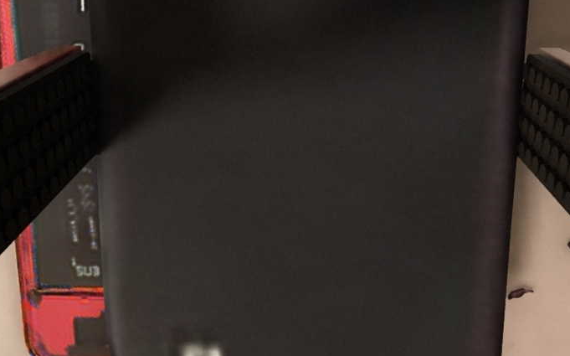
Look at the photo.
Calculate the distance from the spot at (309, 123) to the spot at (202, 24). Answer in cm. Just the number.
2.7
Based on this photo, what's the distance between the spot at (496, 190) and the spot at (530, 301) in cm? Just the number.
7.2
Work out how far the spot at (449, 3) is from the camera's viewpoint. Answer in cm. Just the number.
11.4
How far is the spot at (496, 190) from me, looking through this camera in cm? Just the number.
12.1
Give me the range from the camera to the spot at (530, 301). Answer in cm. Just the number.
17.9
